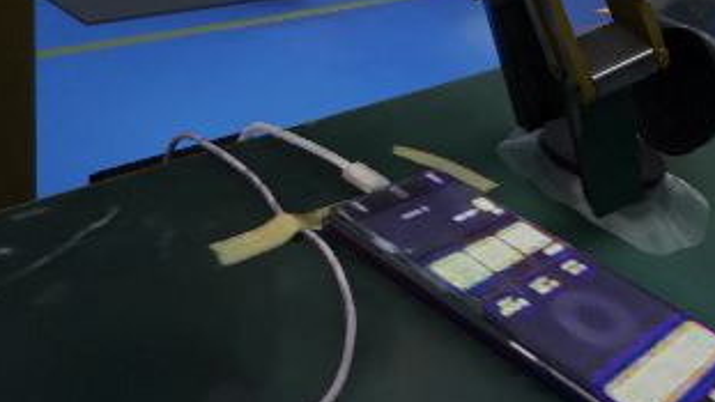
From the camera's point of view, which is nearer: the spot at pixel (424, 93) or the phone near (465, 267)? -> phone near (465, 267)
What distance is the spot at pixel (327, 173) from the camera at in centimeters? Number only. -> 36.1
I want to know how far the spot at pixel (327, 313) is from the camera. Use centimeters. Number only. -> 28.1
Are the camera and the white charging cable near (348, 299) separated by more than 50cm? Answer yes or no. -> No
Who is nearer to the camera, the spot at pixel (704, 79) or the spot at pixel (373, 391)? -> spot at pixel (373, 391)
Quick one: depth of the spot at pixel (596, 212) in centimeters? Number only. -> 35.6
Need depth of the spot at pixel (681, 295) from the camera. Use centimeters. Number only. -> 33.2
